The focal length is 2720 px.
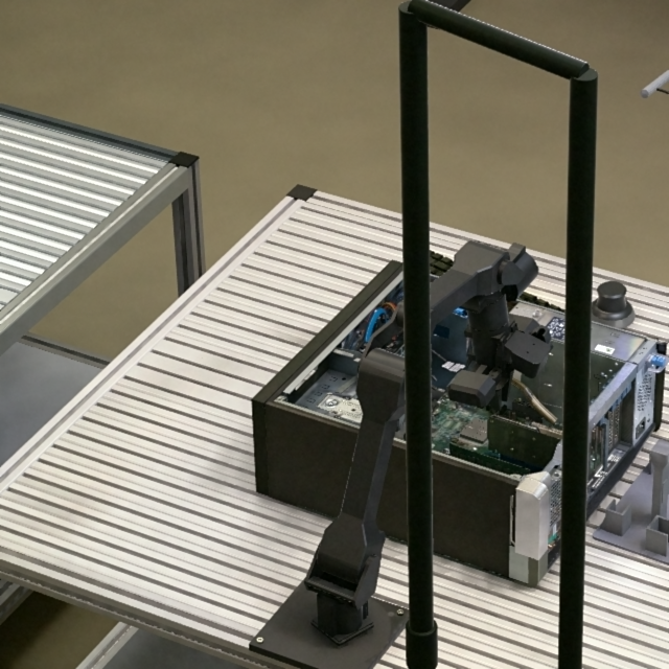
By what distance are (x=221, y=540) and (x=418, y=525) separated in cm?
66.7

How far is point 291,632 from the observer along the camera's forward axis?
374.7cm

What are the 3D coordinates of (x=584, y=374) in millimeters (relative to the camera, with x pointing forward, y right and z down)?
(3055, 281, 45)

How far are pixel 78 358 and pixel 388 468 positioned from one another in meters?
1.470

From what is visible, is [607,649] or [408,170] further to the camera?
[607,649]

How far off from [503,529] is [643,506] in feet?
0.892

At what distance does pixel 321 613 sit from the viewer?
3.718 meters

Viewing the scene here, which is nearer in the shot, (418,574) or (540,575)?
(418,574)

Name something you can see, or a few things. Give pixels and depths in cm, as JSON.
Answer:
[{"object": "graphics card", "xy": [503, 431], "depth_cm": 400.4}]

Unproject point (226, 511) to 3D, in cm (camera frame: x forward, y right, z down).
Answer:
(399.0, -15.9, 26.0)

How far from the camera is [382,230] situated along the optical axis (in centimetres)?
461.9

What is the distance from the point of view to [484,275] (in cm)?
375.1

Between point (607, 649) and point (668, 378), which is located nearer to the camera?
point (607, 649)

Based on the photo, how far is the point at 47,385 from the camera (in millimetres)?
5132

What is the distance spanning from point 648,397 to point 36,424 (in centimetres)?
139.8

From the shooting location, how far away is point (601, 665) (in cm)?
369.6

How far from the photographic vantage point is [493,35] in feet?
9.464

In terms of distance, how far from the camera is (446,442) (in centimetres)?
407.5
